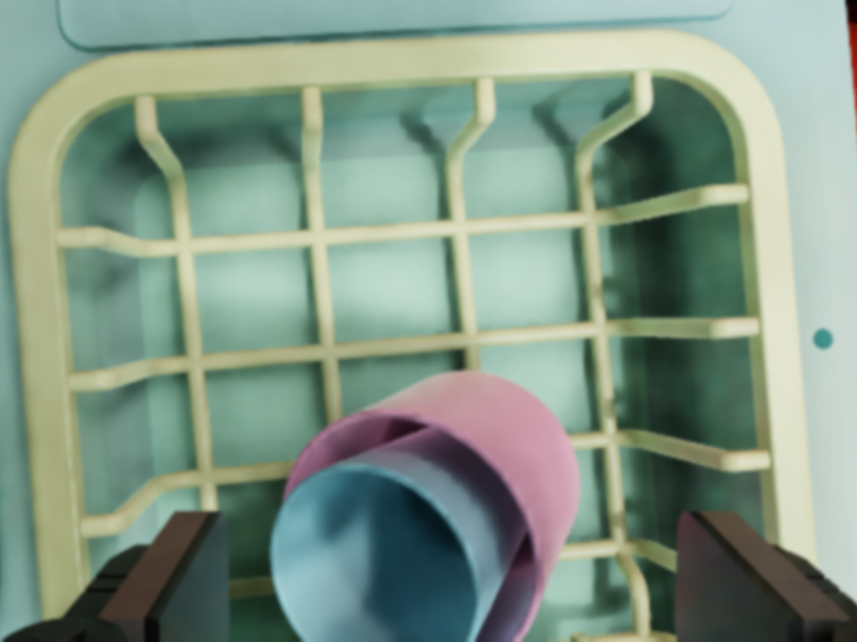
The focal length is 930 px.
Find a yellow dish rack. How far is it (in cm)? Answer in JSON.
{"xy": [31, 256], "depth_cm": 15.8}
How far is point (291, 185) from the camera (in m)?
0.208
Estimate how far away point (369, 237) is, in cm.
20.4
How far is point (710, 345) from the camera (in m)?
0.203
